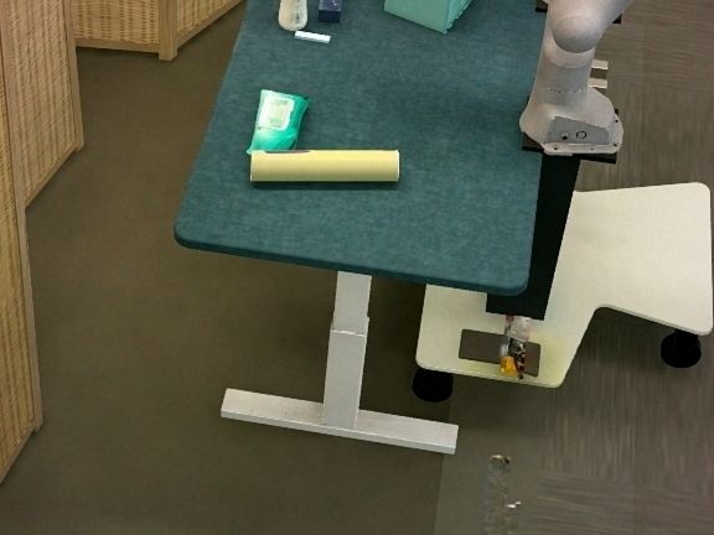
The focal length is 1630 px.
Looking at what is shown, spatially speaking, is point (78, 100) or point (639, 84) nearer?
point (78, 100)

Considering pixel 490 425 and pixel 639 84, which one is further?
pixel 639 84

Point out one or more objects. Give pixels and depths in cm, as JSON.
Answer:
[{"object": "teal wet wipes pack", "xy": [286, 119], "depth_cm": 342.5}, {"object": "long pale yellow cylinder", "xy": [319, 162], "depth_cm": 333.5}]

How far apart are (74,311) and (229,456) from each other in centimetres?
59.4

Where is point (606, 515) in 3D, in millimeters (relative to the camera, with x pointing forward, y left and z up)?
(3756, -574, -572)

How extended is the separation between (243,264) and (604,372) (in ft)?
3.159

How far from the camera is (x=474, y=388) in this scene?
399.5 cm

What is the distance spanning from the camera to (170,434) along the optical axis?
12.559 ft

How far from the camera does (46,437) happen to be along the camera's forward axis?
379.4 cm

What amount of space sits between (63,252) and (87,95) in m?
0.626

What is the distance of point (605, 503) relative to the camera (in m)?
3.780

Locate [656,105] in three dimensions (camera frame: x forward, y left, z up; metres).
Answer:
(4.807, -0.881, 0.476)

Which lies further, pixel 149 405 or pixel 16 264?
pixel 149 405

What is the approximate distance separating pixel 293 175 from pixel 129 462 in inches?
33.94

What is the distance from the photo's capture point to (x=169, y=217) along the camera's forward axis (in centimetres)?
433.2

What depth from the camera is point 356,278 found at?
3485mm

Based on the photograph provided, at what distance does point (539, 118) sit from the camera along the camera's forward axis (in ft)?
11.385

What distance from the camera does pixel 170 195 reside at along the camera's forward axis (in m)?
4.392
